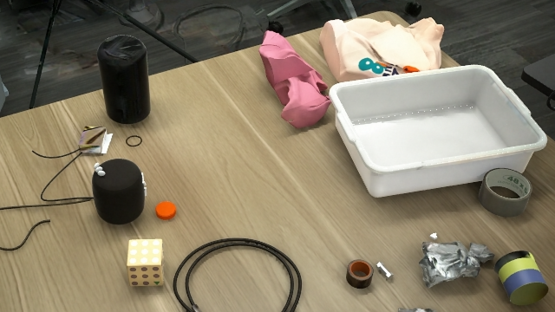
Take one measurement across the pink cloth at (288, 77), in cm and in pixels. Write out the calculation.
Actual size ≈ 10.2 cm
Opposite edges: (270, 85), (313, 68)
Size in pixels = √((313 − 270)² + (85 − 68)²) = 46 px
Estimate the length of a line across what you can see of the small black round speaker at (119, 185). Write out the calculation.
Actual size ≈ 12.0 cm
Opposite edges: (119, 158), (119, 225)
Size in pixels = 225 − 158 = 67 px
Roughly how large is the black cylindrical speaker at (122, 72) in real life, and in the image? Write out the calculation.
Actual size ≈ 18.8 cm
Opposite edges: (120, 35), (127, 124)
Size in pixels = √((127 − 120)² + (124 − 35)²) = 89 px
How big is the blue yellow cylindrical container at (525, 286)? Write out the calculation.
Actual size ≈ 8.8 cm
Opposite edges: (509, 253), (533, 302)
Size in pixels = √((533 − 509)² + (302 − 253)²) = 55 px
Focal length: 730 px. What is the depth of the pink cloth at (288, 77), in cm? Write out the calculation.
Distance from the camera = focal length × actual size / size in pixels = 730 × 10.2 / 46 = 161.9 cm
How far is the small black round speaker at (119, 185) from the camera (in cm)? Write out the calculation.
Distance from the camera = focal length × actual size / size in pixels = 730 × 12.0 / 67 = 130.7 cm
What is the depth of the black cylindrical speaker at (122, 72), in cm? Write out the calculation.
Distance from the camera = focal length × actual size / size in pixels = 730 × 18.8 / 89 = 154.2 cm
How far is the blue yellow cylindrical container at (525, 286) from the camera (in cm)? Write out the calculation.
Distance from the camera = focal length × actual size / size in pixels = 730 × 8.8 / 55 = 116.8 cm
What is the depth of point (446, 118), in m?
1.57
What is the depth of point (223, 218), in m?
1.36
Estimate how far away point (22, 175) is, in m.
1.45
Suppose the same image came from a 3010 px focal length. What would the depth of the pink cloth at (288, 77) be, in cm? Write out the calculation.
Distance from the camera = focal length × actual size / size in pixels = 3010 × 10.2 / 46 = 667.4 cm
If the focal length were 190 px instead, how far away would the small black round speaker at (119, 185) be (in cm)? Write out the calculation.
Distance from the camera = focal length × actual size / size in pixels = 190 × 12.0 / 67 = 34.0 cm
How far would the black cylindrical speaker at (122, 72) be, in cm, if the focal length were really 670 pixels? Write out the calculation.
Distance from the camera = focal length × actual size / size in pixels = 670 × 18.8 / 89 = 141.5 cm
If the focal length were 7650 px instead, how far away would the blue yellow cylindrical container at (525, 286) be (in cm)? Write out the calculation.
Distance from the camera = focal length × actual size / size in pixels = 7650 × 8.8 / 55 = 1224.0 cm
